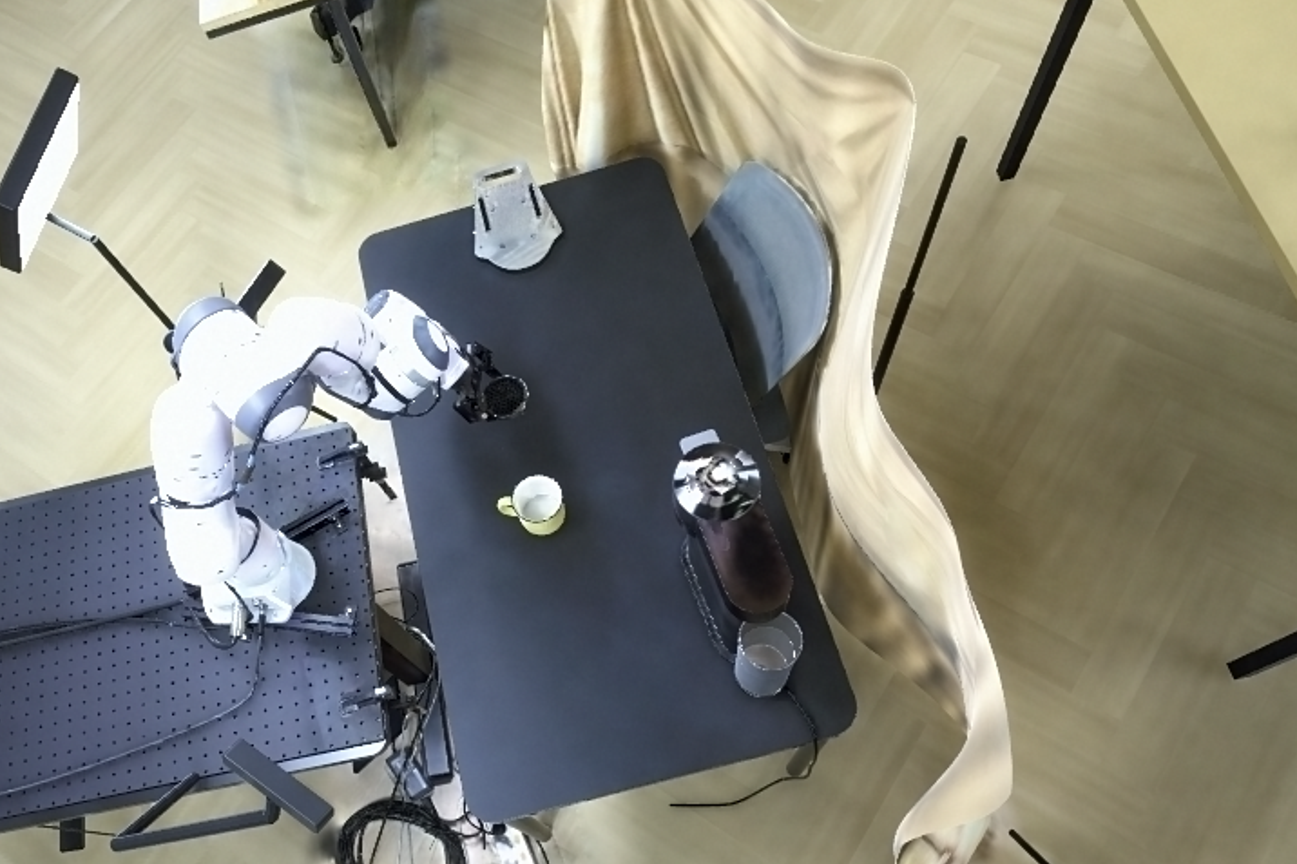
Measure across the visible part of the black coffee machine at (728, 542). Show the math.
Real size ≈ 31.4 cm
Edges: (696, 435), (753, 622)
Apparent size = sqrt((753 - 696)^2 + (622 - 435)^2) = 195 px
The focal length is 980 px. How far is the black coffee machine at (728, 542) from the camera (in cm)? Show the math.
Distance = focal length * real size / apparent size = 980 * 31.4 / 195 = 157.8 cm
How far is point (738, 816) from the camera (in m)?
2.334
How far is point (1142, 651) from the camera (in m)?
2.335
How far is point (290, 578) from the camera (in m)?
1.796
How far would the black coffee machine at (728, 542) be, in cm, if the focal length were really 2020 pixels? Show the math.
Distance = focal length * real size / apparent size = 2020 * 31.4 / 195 = 325.3 cm
